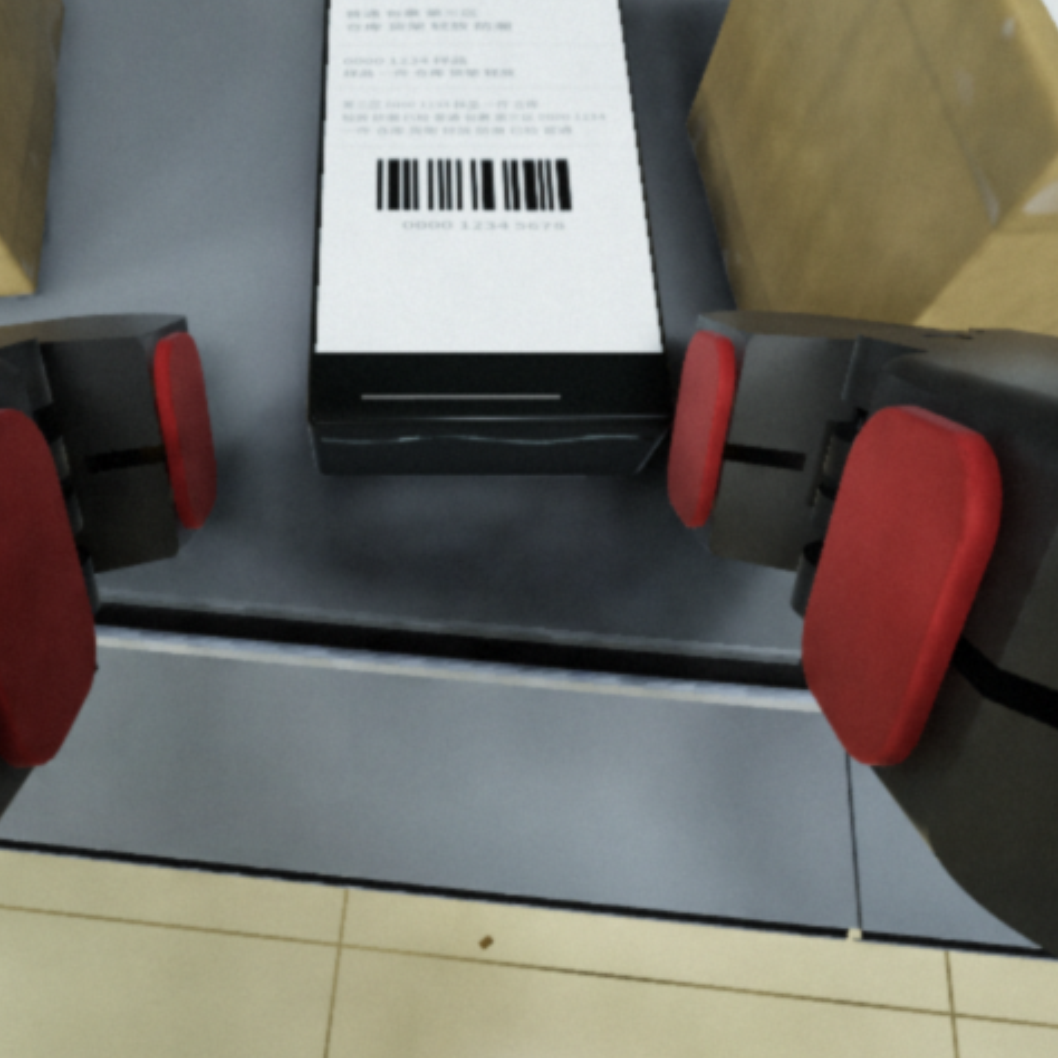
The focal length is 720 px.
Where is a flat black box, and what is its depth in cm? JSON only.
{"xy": [474, 273], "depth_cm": 16.2}
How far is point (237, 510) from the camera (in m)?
0.174
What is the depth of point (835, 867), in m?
0.592
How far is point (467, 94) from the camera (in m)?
0.178
